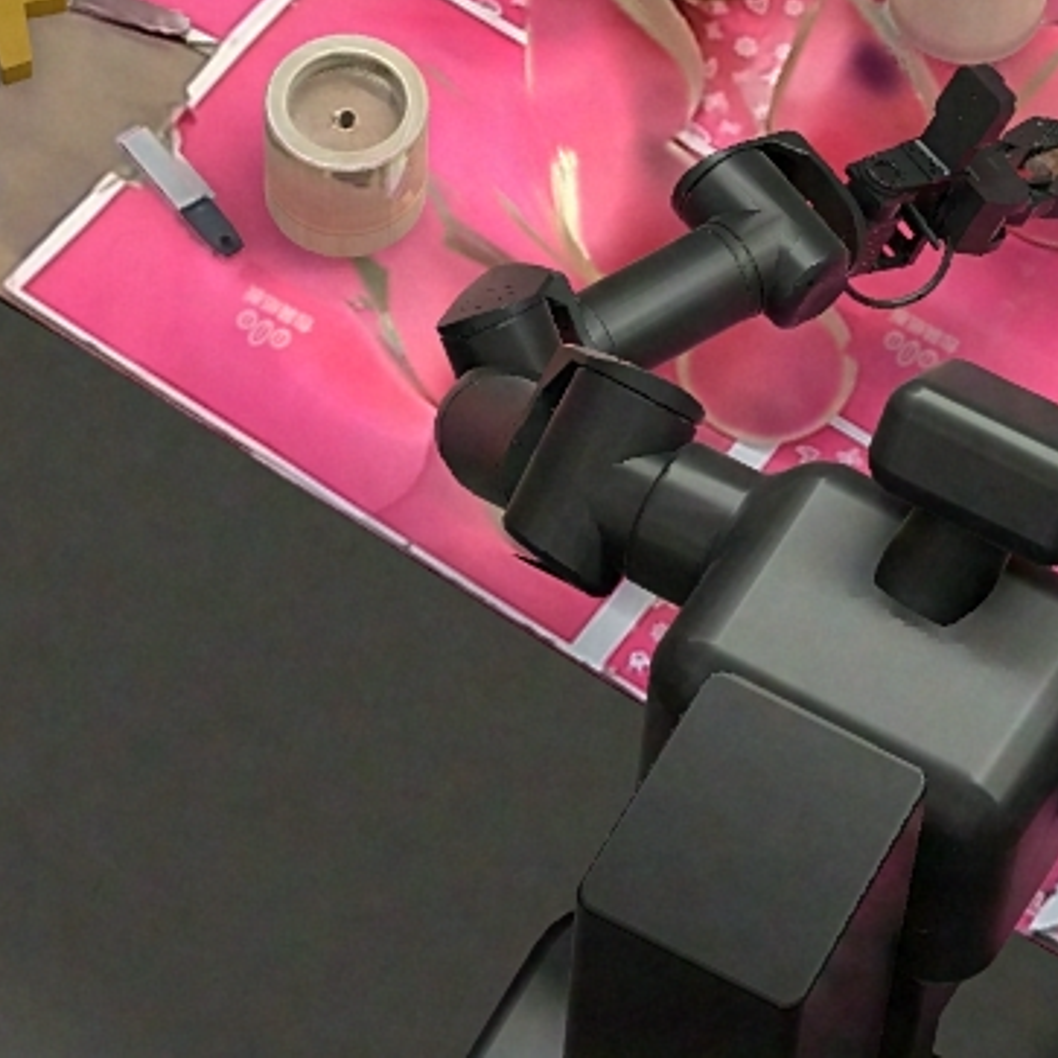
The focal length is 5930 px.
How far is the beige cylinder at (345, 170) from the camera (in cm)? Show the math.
True size ≈ 17.0 cm
Endpoints: (345, 35), (345, 256)
Size in pixels = 256 − 35 = 221 px
Distance = focal length × true size ÷ size in pixels = 5930 × 17.0 ÷ 221 = 456.2 cm
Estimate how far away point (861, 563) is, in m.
3.685
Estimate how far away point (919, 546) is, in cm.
366.3
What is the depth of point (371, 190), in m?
4.433
